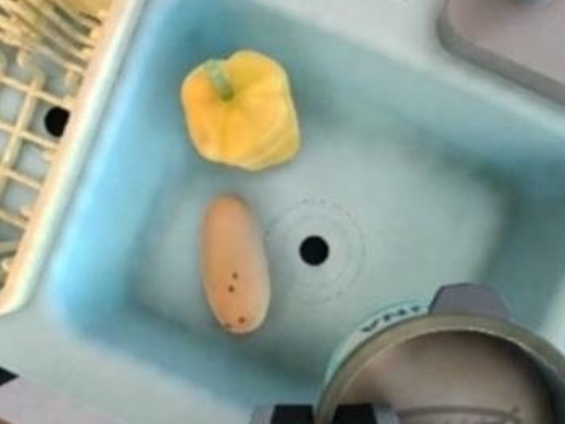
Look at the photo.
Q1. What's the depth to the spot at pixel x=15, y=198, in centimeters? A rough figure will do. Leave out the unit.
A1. 22

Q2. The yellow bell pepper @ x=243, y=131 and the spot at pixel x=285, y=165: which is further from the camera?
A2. spot at pixel x=285, y=165

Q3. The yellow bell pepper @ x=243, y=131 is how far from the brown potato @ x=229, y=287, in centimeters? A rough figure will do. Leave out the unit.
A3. 8

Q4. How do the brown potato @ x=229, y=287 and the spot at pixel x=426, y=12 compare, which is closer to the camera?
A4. spot at pixel x=426, y=12

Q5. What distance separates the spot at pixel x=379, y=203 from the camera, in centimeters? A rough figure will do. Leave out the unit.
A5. 19

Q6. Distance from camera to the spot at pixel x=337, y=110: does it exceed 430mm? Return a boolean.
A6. False

